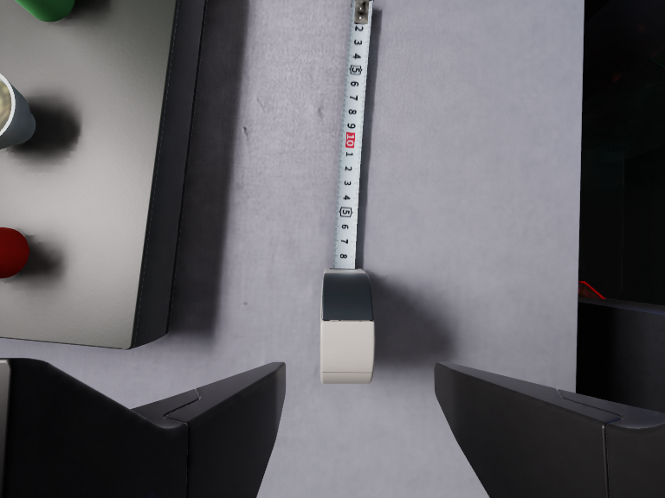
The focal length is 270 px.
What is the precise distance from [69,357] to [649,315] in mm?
484

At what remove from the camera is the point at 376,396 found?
6.99 inches

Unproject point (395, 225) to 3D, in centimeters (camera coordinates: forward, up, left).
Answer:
(18.4, 1.6, -4.3)

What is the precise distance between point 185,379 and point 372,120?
8.62 inches

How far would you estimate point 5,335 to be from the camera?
14.6 centimetres

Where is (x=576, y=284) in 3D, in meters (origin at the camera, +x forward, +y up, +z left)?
(0.181, -0.024, -0.166)

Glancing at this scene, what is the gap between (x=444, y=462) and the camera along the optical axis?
17.5 cm

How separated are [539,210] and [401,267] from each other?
10.4 centimetres

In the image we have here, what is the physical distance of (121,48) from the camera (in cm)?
15.6

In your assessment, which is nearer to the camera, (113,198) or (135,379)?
(113,198)

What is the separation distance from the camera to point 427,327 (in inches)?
7.09

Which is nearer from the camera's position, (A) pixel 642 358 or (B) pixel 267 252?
(B) pixel 267 252

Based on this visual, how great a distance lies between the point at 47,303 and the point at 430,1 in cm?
31.4

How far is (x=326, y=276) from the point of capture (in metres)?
0.143

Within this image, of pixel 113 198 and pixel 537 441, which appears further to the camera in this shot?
pixel 113 198

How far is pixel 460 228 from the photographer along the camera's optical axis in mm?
184

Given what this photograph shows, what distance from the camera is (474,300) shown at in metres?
0.181
